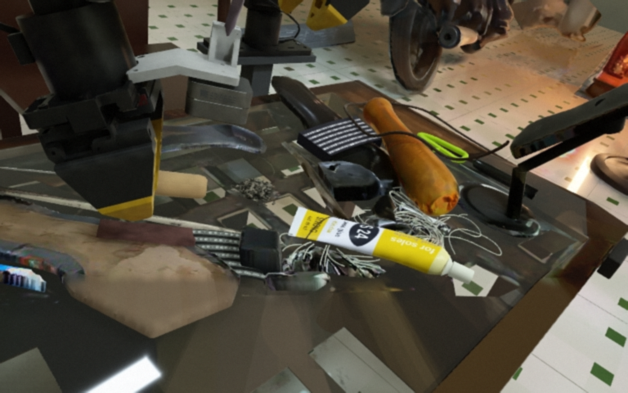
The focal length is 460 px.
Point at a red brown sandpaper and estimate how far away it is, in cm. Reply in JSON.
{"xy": [177, 232], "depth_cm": 37.7}
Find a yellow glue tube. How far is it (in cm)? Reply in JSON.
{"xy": [342, 236], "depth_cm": 40.9}
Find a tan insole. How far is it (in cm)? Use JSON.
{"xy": [187, 277], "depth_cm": 33.8}
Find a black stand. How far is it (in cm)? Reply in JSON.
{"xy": [501, 211], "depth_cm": 52.7}
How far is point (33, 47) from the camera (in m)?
0.270
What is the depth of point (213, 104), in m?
0.299
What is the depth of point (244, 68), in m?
0.858
